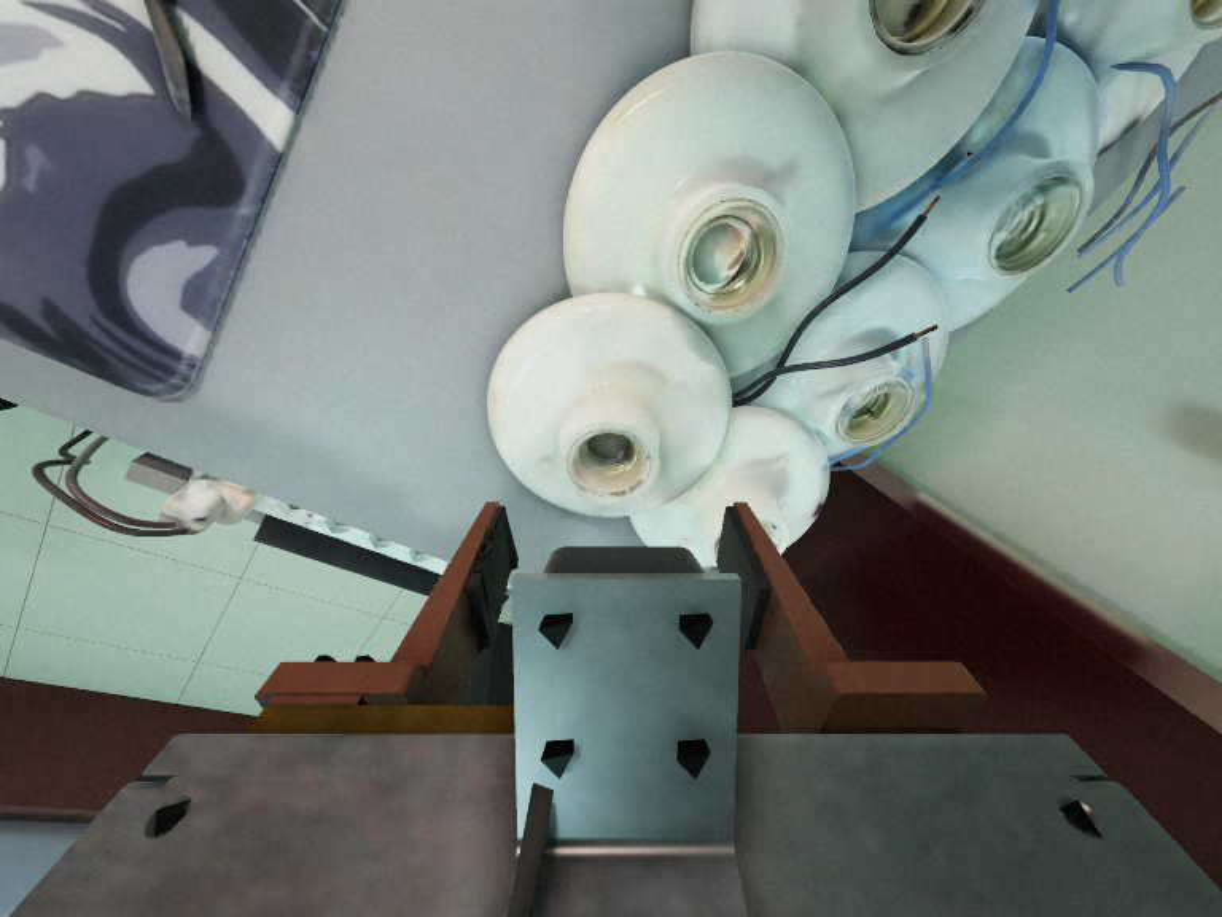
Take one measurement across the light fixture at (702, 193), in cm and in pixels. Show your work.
Physical span ≈ 13.1 cm
Endpoints: (592, 137), (843, 265)
Apparent span = √((843 − 592)² + (265 − 137)²) = 282 px
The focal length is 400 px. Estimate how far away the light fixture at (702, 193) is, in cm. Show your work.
Depth = focal length × physical span ÷ apparent span = 400 × 13.1 ÷ 282 = 18.6 cm
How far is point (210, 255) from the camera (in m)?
0.172
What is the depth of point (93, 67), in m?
0.141
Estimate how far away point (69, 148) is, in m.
0.149
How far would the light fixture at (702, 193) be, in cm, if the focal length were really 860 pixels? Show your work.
Depth = focal length × physical span ÷ apparent span = 860 × 13.1 ÷ 282 = 40.0 cm
